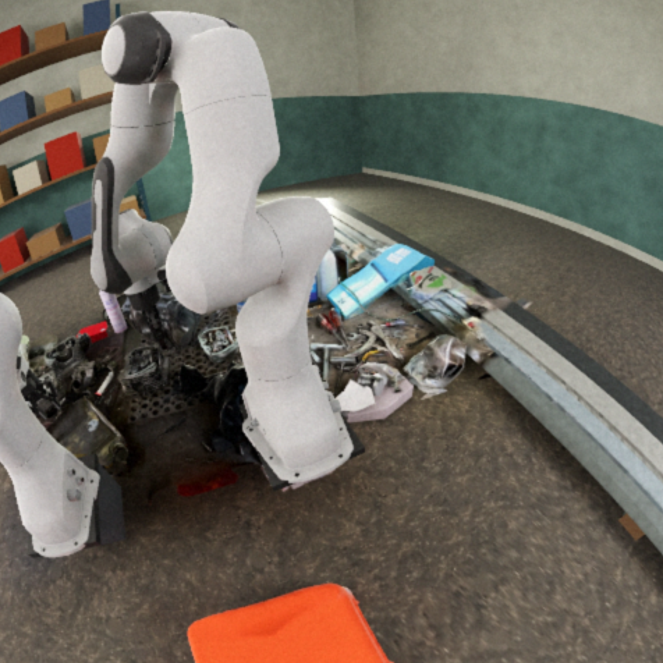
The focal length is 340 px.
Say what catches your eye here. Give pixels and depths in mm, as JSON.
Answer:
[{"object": "light blue box", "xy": [406, 259], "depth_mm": 1145}, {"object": "orange plastic stool", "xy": [254, 652], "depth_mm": 288}, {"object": "crumpled plastic bag", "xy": [440, 358], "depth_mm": 849}]

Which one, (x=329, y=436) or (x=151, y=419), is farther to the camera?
(x=151, y=419)

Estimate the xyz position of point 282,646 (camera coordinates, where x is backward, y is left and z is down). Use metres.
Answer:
(-0.297, 0.063, 0.404)

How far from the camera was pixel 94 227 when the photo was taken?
46.1cm

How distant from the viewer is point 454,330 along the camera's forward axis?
0.941m

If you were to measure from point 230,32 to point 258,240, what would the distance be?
0.843 ft

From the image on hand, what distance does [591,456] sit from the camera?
0.544m

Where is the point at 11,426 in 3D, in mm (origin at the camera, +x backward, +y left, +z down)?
(-337, 486, 146)

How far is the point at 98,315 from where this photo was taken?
129.2 centimetres

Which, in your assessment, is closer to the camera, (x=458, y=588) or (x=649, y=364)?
(x=458, y=588)

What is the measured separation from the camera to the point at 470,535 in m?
0.524

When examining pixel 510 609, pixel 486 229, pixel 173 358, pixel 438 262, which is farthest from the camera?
pixel 486 229

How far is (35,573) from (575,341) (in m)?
1.672

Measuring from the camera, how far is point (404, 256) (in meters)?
1.147

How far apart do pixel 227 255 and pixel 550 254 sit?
1818 millimetres

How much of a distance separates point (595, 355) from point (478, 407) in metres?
0.530

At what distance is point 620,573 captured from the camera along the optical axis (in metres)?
0.368

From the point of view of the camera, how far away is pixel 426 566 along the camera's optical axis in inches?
19.21
